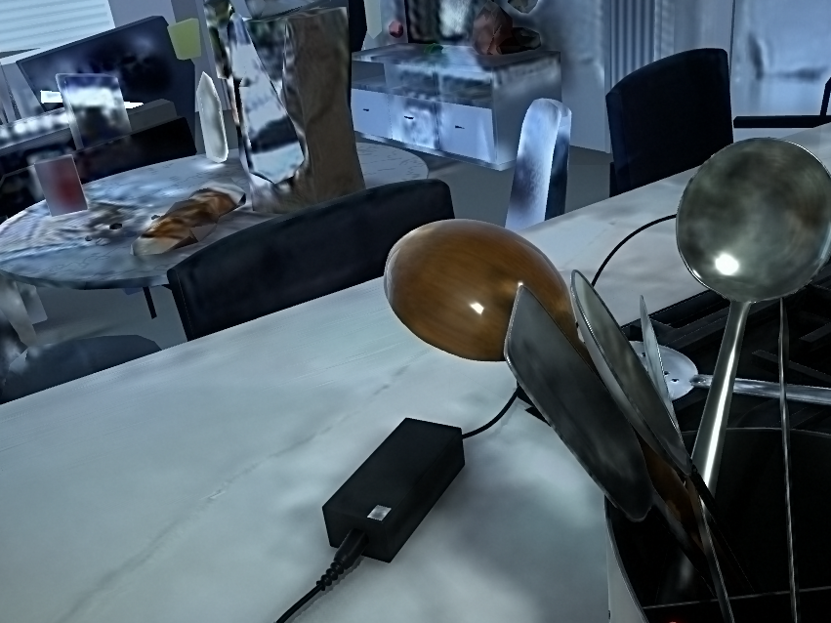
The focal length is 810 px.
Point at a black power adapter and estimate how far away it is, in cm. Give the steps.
Pixel: (384, 484)
Endpoints: (363, 462), (428, 512)
Span in the image = sqrt((428 - 363)^2 + (512 - 462)^2) = 82 px
Actual span: about 5.4 cm
Depth = focal length * actual span / span in the image = 810 * 5.4 / 82 = 53.3 cm
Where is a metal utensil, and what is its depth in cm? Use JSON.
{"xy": [605, 331], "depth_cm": 28.8}
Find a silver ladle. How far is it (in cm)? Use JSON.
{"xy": [748, 254], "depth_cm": 35.7}
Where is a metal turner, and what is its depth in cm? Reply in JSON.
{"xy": [631, 487], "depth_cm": 27.4}
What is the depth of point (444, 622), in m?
0.445
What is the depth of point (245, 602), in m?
0.478
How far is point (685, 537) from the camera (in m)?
0.292
